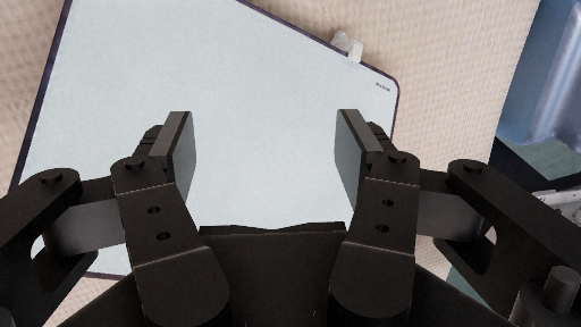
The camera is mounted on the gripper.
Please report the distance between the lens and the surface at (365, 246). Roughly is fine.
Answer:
7 centimeters
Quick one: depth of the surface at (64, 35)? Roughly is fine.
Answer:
27 centimeters
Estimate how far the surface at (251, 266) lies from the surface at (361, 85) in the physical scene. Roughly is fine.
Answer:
35 centimeters
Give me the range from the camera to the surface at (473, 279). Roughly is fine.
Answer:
11 centimeters
